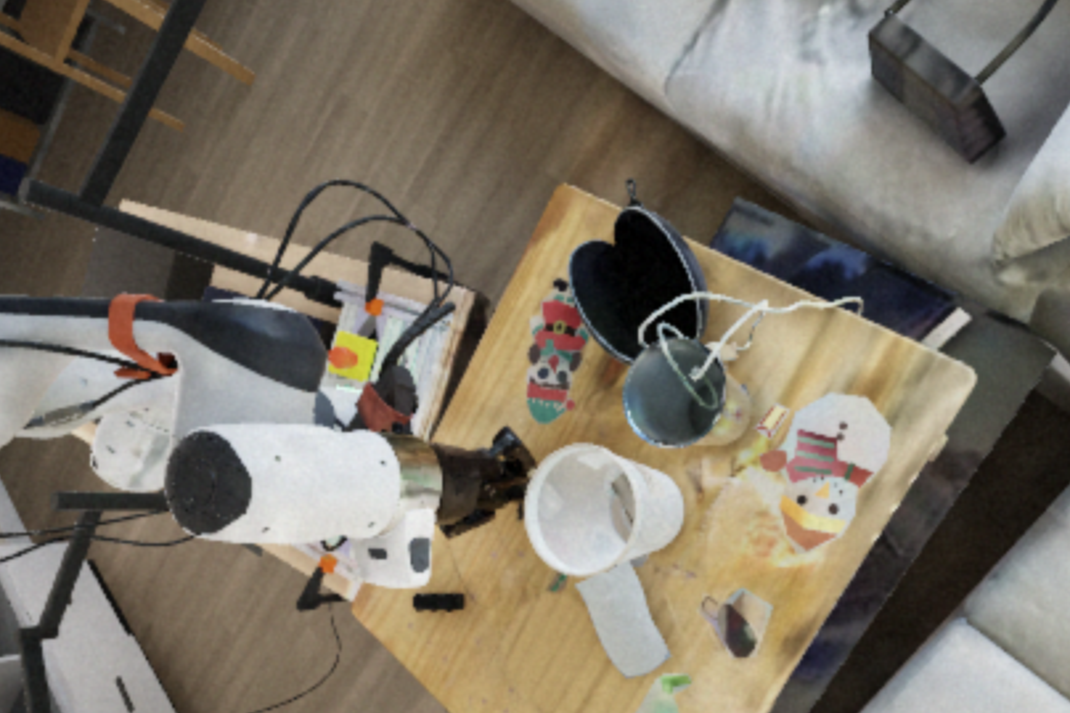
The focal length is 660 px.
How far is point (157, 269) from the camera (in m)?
1.449
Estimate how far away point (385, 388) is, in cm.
59.6
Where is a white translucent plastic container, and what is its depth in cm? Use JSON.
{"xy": [591, 542], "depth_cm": 65.8}
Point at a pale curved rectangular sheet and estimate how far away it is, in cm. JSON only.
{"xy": [618, 616], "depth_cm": 67.5}
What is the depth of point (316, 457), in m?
0.459
